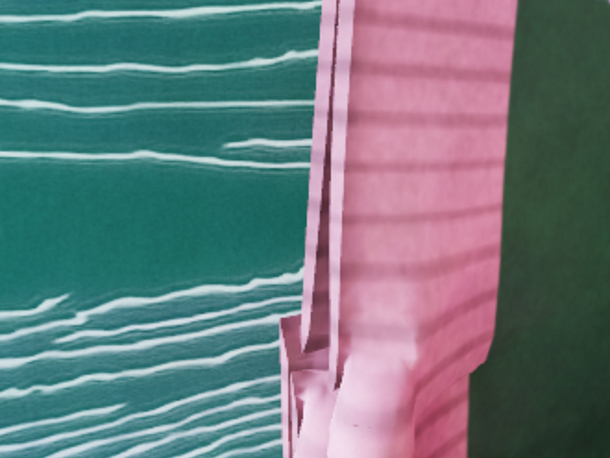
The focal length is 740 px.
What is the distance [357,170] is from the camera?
10.5 cm

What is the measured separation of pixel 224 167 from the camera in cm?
34.0

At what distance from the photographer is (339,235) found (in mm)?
105

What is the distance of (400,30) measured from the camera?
0.342 feet

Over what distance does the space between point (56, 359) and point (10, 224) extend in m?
0.063

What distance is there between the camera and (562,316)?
0.134 m

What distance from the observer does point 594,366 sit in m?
0.141

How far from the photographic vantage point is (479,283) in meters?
0.118

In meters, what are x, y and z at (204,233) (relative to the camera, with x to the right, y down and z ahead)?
(-0.045, 0.001, 0.343)

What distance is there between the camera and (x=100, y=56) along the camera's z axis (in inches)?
12.66

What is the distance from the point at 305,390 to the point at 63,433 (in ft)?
0.885

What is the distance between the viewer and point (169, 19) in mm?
324

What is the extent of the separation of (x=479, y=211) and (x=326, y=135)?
28mm

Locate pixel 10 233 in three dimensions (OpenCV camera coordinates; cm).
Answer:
(-12.5, 0.1, 32.8)

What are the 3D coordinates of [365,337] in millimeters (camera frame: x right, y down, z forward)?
(9, 15, 106)

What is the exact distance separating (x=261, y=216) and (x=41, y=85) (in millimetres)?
111
